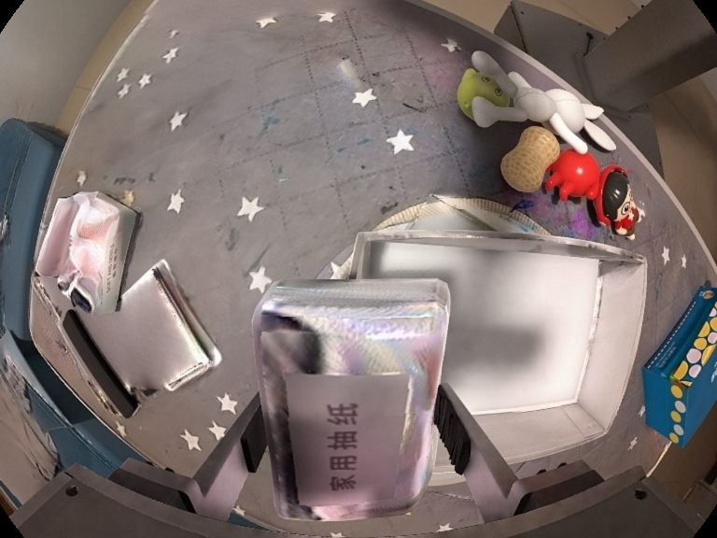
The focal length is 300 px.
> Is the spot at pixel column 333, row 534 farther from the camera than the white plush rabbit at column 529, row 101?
yes
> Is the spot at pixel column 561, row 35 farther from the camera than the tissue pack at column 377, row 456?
yes
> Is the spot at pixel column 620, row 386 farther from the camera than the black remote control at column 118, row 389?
no
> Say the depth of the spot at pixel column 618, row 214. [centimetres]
21.8 cm
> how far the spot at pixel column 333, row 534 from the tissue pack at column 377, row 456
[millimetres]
342 mm
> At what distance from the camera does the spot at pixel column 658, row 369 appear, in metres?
0.237 m
